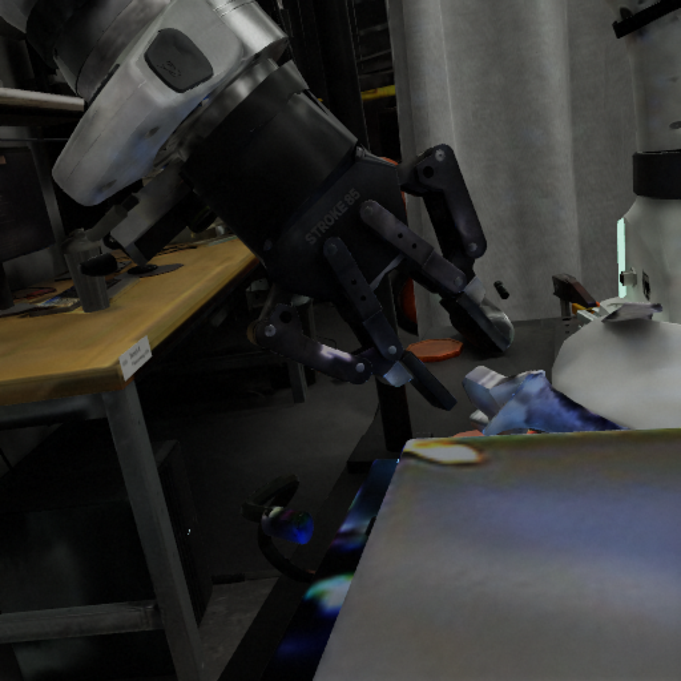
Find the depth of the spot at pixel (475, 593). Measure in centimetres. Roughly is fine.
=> ~16 centimetres.
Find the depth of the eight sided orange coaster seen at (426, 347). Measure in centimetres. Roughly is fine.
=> ~80 centimetres.
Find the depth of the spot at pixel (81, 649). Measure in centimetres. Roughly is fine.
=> ~158 centimetres.
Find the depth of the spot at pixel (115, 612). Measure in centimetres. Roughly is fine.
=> ~146 centimetres.
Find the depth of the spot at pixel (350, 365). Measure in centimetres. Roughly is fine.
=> ~34 centimetres.
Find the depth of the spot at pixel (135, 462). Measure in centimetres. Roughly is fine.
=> ~135 centimetres.
